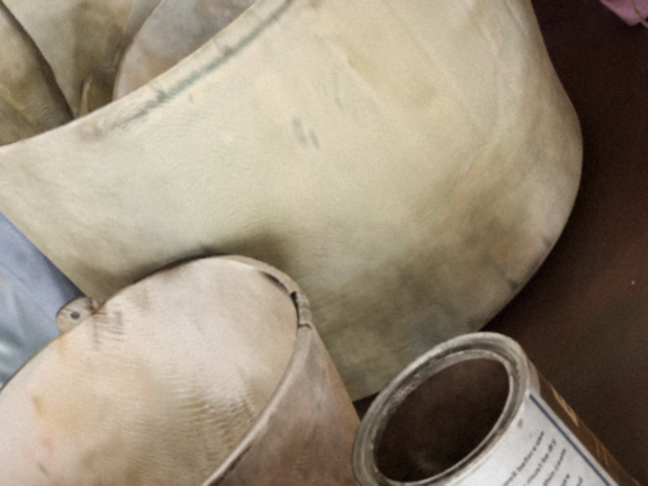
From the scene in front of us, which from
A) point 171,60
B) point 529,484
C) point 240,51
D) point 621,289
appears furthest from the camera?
point 171,60

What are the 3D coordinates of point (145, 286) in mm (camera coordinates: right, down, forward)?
(-102, 25, 1742)

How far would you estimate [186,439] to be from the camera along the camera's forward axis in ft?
5.888

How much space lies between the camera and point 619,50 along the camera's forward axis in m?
1.950

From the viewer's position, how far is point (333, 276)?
5.756ft

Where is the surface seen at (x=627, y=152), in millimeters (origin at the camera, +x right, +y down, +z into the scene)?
(185, -55, 1867)

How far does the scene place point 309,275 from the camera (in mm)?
1751

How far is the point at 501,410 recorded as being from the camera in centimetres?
164.9

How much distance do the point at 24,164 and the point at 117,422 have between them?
170mm

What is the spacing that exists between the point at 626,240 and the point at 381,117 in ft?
0.620

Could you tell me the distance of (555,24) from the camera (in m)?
2.017

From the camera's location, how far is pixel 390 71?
170.3 cm

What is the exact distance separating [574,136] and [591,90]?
8.1cm

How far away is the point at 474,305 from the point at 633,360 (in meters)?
0.123

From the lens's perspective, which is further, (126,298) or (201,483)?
(126,298)

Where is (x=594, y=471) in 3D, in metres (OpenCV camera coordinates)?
(0.140, 0.119, 1.585)

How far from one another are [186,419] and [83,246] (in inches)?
4.65

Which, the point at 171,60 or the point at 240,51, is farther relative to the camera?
the point at 171,60

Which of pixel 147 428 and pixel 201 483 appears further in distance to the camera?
pixel 147 428

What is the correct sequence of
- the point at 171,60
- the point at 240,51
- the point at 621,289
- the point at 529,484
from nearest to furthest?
the point at 529,484 < the point at 240,51 < the point at 621,289 < the point at 171,60

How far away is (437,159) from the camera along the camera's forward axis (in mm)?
1739

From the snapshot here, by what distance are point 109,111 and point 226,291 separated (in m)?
0.133

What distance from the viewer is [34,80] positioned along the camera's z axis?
1843mm
